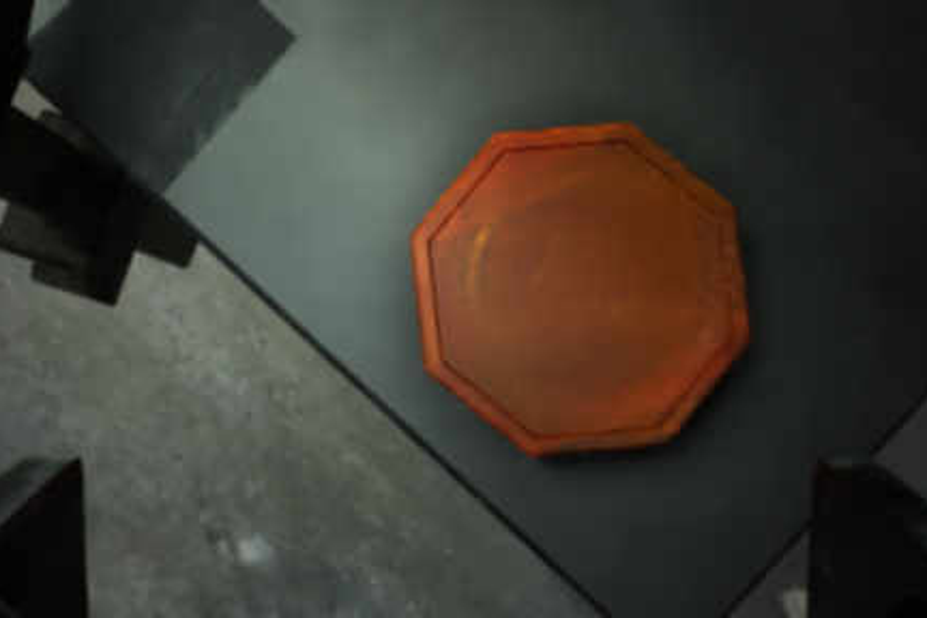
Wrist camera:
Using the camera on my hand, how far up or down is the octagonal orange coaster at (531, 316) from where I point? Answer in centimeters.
Up by 1.2 centimetres
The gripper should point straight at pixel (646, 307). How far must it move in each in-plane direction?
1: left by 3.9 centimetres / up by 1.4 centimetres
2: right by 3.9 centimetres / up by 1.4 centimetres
2
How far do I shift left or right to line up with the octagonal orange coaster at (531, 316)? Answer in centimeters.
Right by 1.7 centimetres
